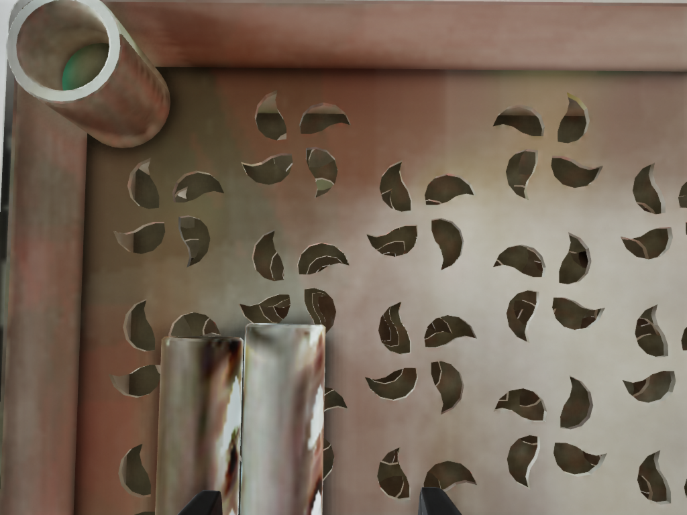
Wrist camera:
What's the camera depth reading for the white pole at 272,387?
13.6 cm.

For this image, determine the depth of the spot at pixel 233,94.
15.5 cm.

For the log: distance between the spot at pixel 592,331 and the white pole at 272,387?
6.4 cm.

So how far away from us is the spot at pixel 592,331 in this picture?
15.1 cm.

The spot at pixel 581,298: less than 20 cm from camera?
Yes.

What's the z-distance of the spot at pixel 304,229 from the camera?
15.3 cm.

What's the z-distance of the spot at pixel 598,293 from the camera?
15.1 cm.

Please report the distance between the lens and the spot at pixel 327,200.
15.3 cm.

